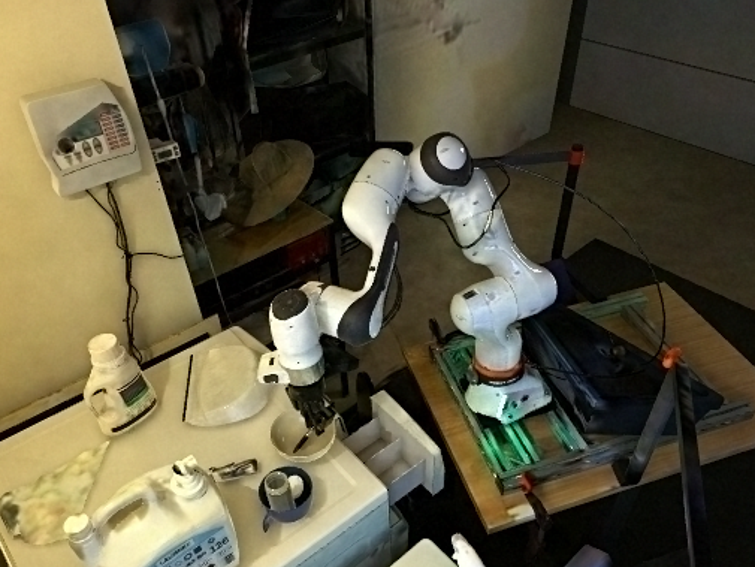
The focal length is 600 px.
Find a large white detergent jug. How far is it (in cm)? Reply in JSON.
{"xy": [147, 528], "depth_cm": 95.2}
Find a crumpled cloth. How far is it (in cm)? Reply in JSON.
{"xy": [20, 515], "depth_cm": 119.3}
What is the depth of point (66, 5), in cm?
111.9
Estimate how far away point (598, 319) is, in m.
1.841
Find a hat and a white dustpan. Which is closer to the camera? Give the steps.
Hat: at (262, 190), depth ≈ 200.6 cm
White dustpan: at (220, 397), depth ≈ 139.3 cm
Comparison: 139.3 < 200.6
Closer to the camera: white dustpan
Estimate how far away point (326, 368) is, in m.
1.202
